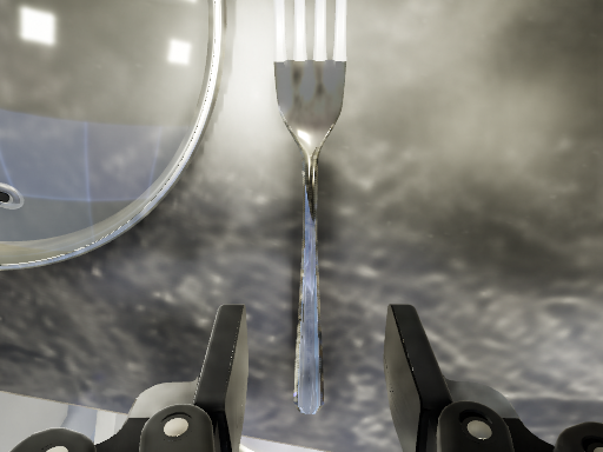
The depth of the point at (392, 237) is 0.167 m.
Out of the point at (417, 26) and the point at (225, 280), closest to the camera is the point at (417, 26).
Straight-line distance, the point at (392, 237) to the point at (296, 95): 0.062 m.
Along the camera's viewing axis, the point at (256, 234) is 0.166 m out.
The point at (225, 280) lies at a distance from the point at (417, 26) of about 0.109 m.
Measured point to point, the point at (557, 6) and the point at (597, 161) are 0.053 m apart.
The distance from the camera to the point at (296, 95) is 0.141 m.
